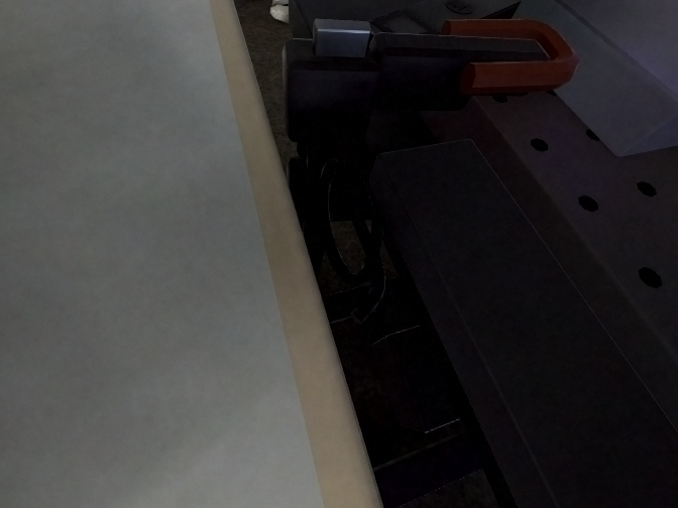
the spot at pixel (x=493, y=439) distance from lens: 79 mm.
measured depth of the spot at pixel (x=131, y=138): 80 mm.
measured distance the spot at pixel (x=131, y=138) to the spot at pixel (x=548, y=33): 146 mm.
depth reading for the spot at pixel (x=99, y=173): 73 mm.
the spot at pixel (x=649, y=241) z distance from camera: 88 mm.
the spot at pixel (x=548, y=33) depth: 105 mm.
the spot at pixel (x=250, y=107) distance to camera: 92 mm.
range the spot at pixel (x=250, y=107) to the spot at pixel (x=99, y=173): 49 mm.
